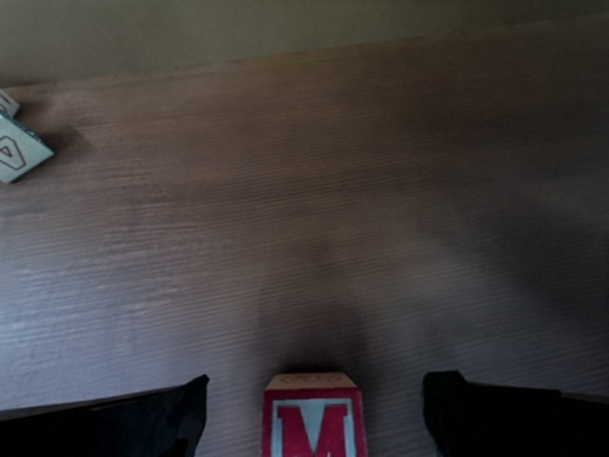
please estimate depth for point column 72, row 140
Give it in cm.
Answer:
Around 15.4 centimeters.
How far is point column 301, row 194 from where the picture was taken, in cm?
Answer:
I'd estimate 13.4 centimeters.
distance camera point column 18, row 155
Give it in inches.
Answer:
Its depth is about 5.3 inches.
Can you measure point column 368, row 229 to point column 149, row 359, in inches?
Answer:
approx 4.7 inches
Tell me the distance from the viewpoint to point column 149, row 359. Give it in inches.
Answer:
About 3.9 inches from the camera.
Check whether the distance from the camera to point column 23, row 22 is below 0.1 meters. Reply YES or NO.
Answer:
NO
